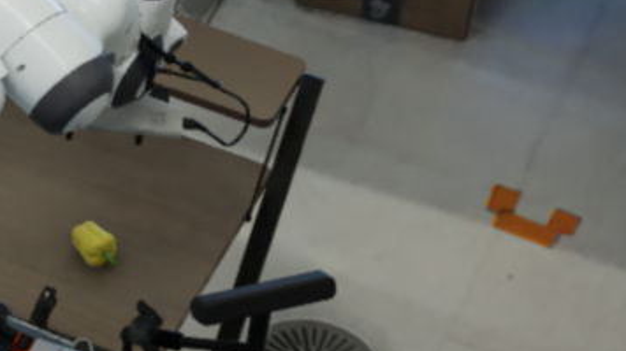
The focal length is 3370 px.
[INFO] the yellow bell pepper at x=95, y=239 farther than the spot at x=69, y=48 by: 2.6ft
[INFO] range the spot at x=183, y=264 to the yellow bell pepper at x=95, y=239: 0.4ft
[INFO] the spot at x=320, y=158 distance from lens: 19.0ft
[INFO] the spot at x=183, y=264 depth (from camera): 15.0ft
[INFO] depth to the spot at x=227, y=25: 19.7ft
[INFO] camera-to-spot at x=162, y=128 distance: 13.9ft
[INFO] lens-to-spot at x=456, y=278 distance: 18.4ft
